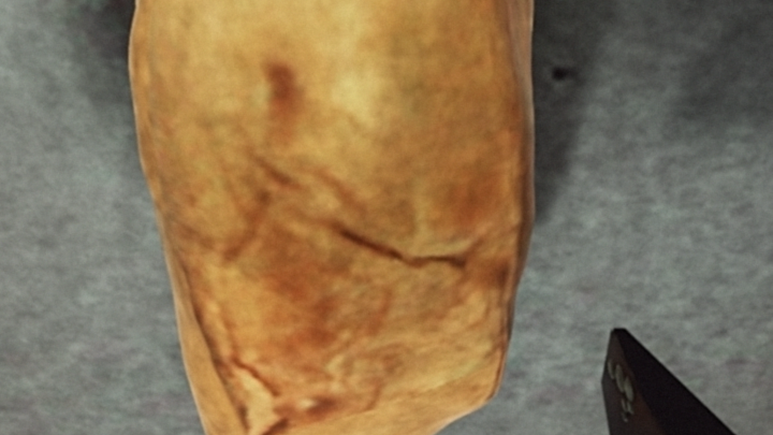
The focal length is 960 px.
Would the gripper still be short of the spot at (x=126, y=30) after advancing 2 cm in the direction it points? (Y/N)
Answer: Y
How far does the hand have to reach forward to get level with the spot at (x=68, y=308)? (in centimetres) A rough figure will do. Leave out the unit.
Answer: 4
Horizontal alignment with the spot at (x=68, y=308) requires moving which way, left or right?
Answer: left
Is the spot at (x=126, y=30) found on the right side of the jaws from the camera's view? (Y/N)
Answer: N
